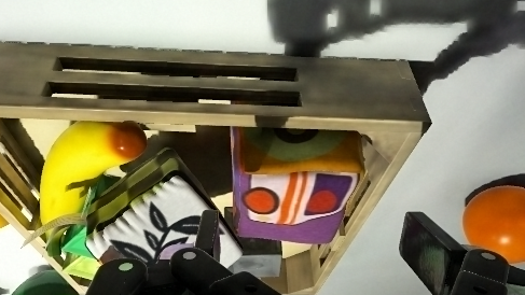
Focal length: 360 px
Input: TCP to the surface at (26,27), side/vertical/depth components?
Output: Left 151 millimetres, up 86 millimetres, forward 76 millimetres
Input: Report the horizontal and vertical correction that brings the gripper in line with the small multicoloured box @ (282,184).
Output: Left 8 millimetres, up 7 millimetres
Input: Give the fingertip-relative position of the surface at (250,111), gripper frame.
Output: Left 25 millimetres, up 44 millimetres, forward 41 millimetres
Input: Robot, how far up or down in your own frame do you need to shift to line up with the surface at (341,24)?
Output: Up 88 millimetres
Input: Does the surface at (341,24) sit on the left-hand side of the gripper in this picture? Return a boolean.
Output: False
